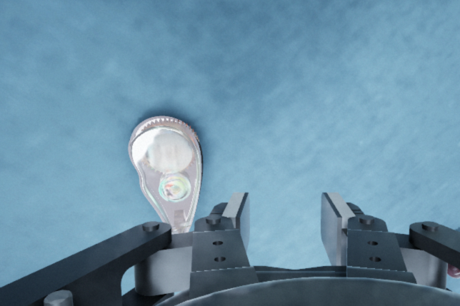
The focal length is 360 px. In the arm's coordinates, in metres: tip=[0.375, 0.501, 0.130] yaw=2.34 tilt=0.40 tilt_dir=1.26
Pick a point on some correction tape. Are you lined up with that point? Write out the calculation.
Correction tape: at (158, 157)
Going straight down, the gripper lands at: (255, 132)
Error right in the image ~ -0.059 m
Error up in the image ~ -0.003 m
Image right, in the arm's axes = (cos(yaw), sin(yaw)) = (cos(2.34), sin(2.34)) = (-0.696, 0.718)
Image up, in the arm's axes = (-sin(yaw), cos(yaw)) = (-0.718, -0.696)
Move = error right * image right + error up * image up = -0.059 * (-0.696, 0.718) + (-0.003) * (-0.718, -0.696) = (0.043, -0.040) m
Goal = tip + move = (0.375, 0.501) + (0.043, -0.040) = (0.418, 0.461) m
Length of the move = sqrt(0.043**2 + (-0.040)**2) = 0.059 m
Lined up (within 0.02 m)? 0.059 >= 0.02, so no
